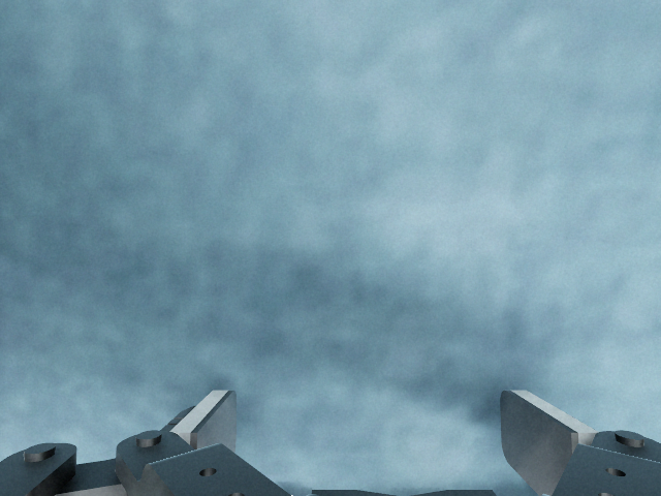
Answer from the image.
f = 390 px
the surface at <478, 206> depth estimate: 11.5 cm
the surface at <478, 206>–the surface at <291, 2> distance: 7.7 cm
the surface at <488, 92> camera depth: 10.8 cm
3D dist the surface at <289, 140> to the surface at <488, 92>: 5.7 cm
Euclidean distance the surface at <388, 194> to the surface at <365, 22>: 4.7 cm
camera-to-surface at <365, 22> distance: 10.4 cm
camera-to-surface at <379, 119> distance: 11.0 cm
